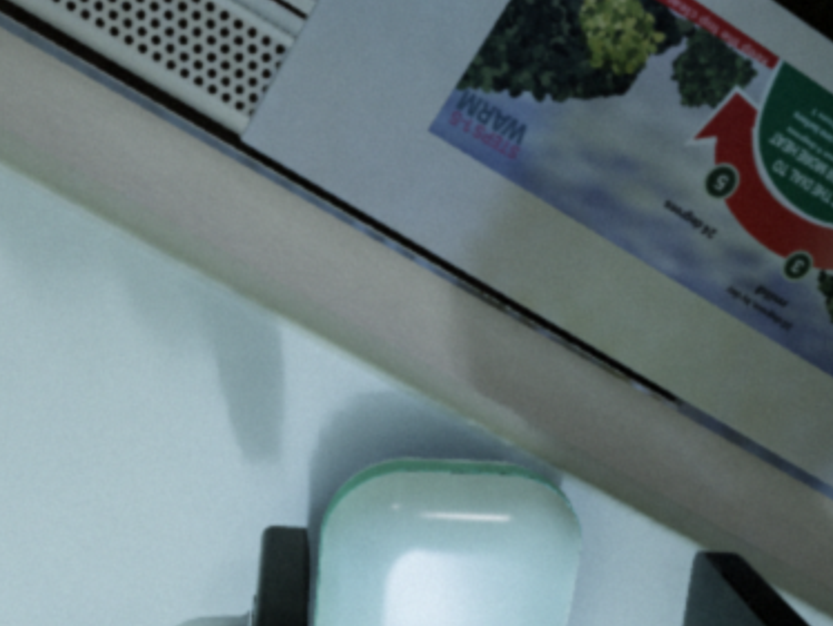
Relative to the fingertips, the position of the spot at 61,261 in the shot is higher.
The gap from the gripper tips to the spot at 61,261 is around 9 centimeters.
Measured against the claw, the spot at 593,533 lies right.
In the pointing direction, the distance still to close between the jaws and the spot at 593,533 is 2 centimeters.
